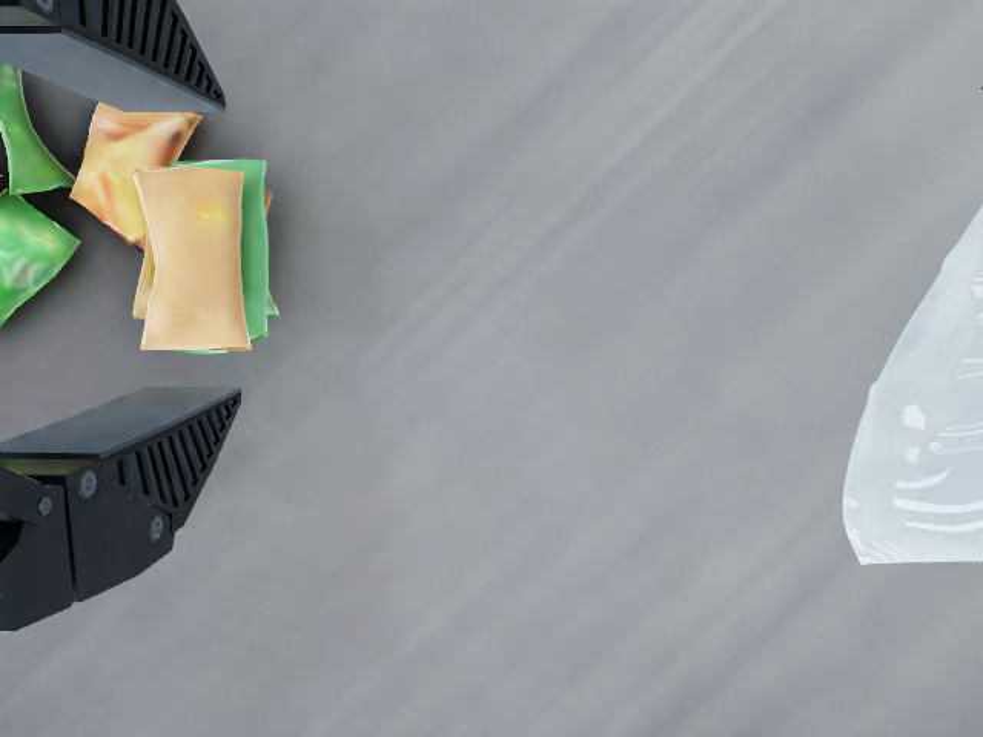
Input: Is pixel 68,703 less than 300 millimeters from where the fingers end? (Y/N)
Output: Y.
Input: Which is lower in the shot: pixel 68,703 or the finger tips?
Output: Pixel 68,703.
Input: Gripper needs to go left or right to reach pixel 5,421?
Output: Left.
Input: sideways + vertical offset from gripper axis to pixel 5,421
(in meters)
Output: Left: 0.096 meters / down: 0.060 meters.
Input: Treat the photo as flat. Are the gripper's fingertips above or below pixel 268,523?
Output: Above.
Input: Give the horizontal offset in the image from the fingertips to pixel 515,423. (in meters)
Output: Right: 0.090 meters.
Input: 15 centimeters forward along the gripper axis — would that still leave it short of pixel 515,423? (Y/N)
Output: N.
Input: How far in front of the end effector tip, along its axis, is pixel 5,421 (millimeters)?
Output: 44 millimeters.
